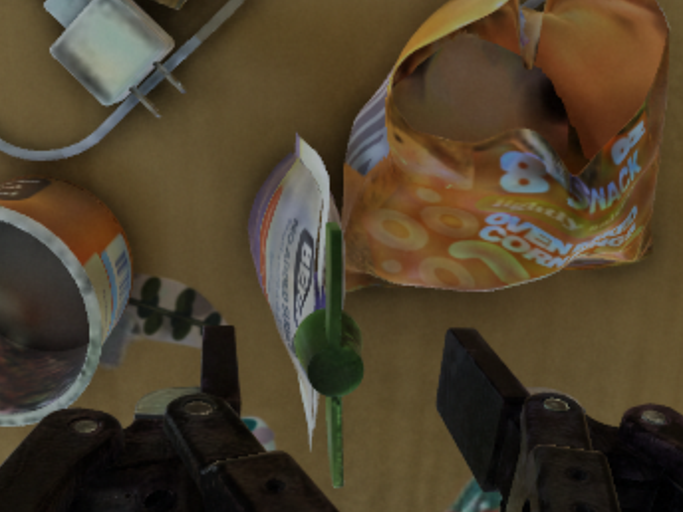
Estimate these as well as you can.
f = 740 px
So how far away from us is the white cable at pixel <64, 2> in this picture?
(a) 514 mm (b) 243 mm
(b) 243 mm
What distance is the small white charger plug at pixel <116, 28> from the camera at?
(a) 153 mm (b) 239 mm (c) 98 mm
(b) 239 mm
What's the distance to point <455, 356> from the camera position?
(a) 86 mm (b) 164 mm
(b) 164 mm
What distance separates the orange snack bag at pixel <491, 165> from the camera?
(a) 302 mm (b) 434 mm (c) 210 mm
(c) 210 mm
What's the as-the-crow-flies distance from the white cable at pixel <64, 2> to point <437, 481>?
(a) 76 mm (b) 139 mm (c) 252 mm (d) 42 mm
(c) 252 mm
Is point <183, 169> further away from the camera than point <437, 481>?
(a) No (b) Yes
(a) No
What's the z-distance of point <453, 487> from the camera?
(a) 157 mm (b) 326 mm
(b) 326 mm
